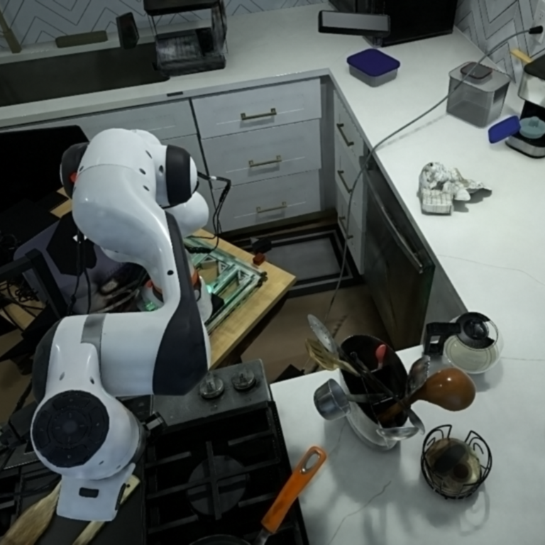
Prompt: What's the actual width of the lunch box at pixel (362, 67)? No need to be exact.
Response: The lunch box at pixel (362, 67): about 20 cm.

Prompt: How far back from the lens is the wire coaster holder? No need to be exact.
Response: Around 88 cm.

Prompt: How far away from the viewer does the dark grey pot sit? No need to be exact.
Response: The camera is 79 cm from the dark grey pot.

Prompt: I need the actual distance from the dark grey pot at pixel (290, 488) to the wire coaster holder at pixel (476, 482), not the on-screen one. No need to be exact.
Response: About 33 cm.

